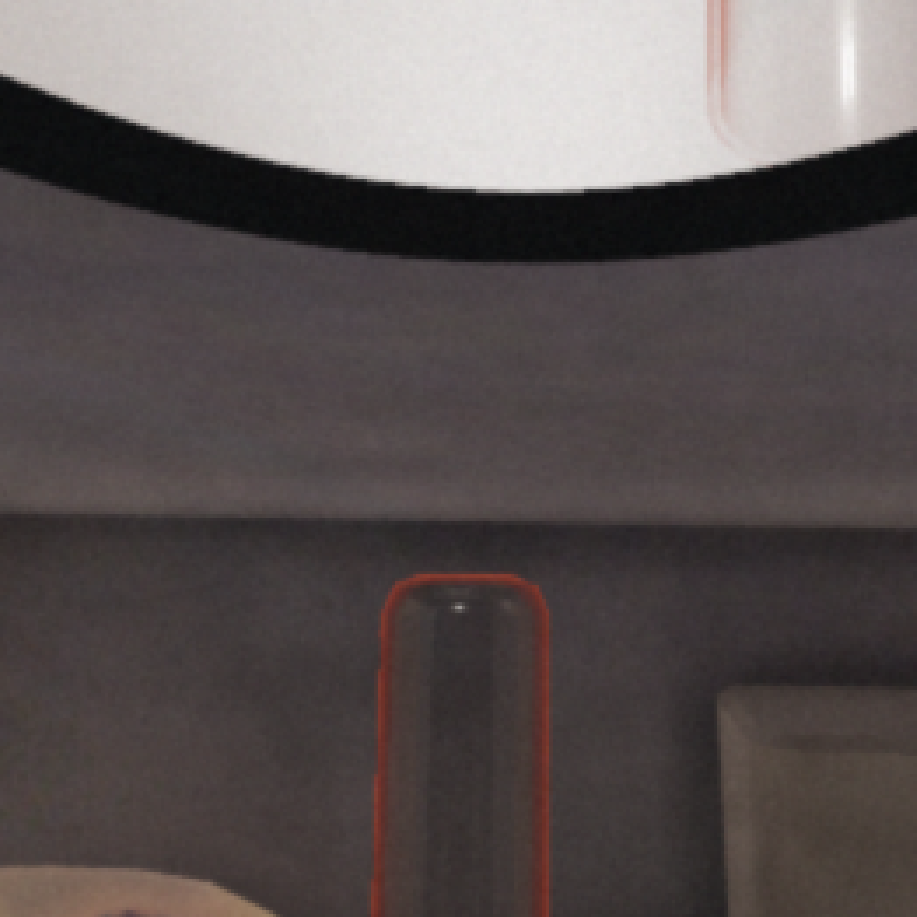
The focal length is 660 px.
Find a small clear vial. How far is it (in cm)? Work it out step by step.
Location: (495, 778)
Endpoints: (378, 775), (548, 775)
Size in the image = 548 - 378 = 170 px
Real size ≈ 1.6 cm
Distance = focal length × real size / size in the image = 660 × 1.6 / 170 = 6.2 cm
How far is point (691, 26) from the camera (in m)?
0.078
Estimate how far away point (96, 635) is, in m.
0.109
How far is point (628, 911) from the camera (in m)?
0.091
